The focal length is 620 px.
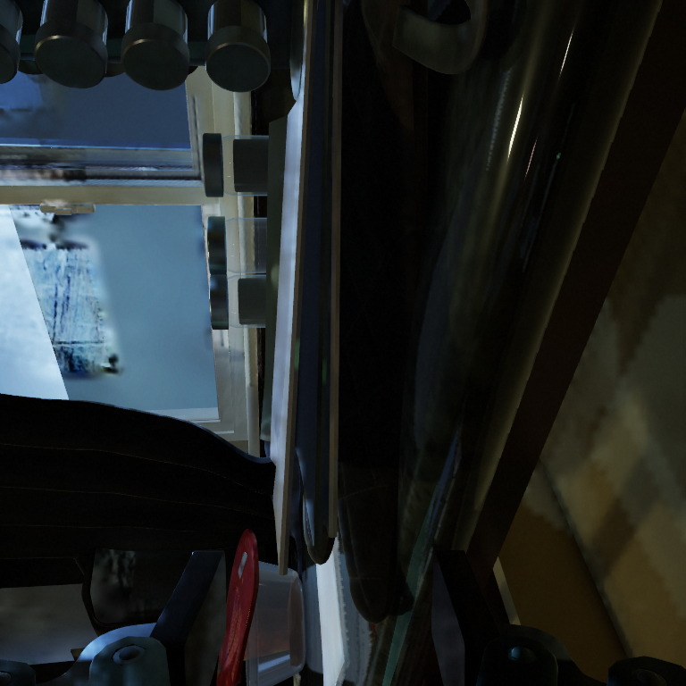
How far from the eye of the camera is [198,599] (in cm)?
12.4

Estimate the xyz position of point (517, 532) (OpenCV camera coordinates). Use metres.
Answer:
(0.119, 0.129, 0.423)

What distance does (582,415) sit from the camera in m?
0.410

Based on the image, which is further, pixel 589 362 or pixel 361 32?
pixel 589 362

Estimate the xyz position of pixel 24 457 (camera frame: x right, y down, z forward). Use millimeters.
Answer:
(-502, 181, 980)

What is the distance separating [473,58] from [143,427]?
90.4 centimetres

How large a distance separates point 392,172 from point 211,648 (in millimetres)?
145

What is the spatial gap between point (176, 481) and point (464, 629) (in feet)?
3.120

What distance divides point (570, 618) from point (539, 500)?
0.086 m

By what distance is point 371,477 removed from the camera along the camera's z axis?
0.888 ft

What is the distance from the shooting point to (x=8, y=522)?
40.91 inches

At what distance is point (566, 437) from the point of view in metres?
0.432

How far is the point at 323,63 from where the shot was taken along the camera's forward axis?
0.187 metres

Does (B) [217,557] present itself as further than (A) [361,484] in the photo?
No

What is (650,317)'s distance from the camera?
33.6 cm

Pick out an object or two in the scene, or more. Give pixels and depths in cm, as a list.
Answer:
- red lid (242, 587): 80.6 cm

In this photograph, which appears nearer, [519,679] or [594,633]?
[519,679]

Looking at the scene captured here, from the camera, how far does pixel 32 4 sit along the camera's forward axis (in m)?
0.439
